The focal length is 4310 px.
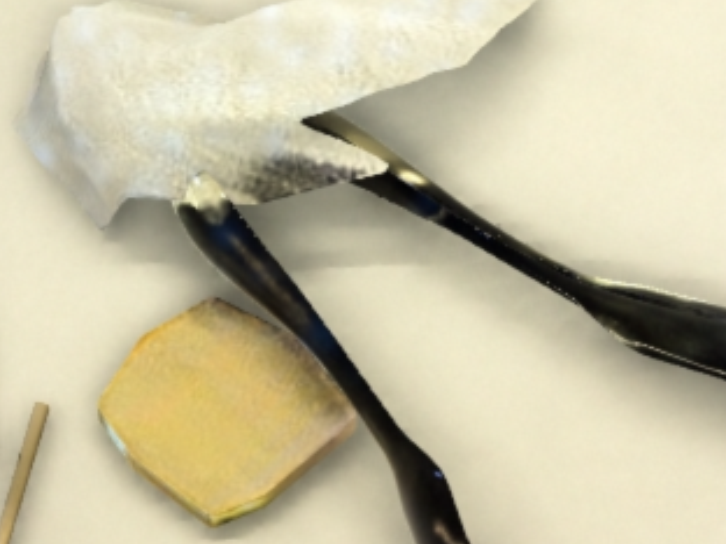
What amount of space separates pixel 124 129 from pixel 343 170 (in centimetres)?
7.5

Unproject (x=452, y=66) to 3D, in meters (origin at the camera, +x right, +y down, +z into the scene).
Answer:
(0.031, -0.070, 1.473)

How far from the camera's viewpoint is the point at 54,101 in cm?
147.5

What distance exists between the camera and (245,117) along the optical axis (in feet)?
4.754

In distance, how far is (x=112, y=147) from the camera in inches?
57.36

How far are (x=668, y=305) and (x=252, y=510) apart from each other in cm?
15.4

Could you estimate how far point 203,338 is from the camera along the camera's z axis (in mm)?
1448

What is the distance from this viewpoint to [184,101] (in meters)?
1.459

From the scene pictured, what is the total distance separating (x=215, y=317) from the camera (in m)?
1.452

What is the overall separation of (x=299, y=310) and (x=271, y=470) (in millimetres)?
54

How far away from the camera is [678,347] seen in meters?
1.456

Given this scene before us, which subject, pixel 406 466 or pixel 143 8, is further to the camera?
pixel 143 8

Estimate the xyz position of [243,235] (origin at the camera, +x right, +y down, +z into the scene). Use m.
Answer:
(-0.040, -0.012, 1.440)

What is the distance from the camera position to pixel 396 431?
4.612ft

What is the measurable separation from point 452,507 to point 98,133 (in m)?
0.188
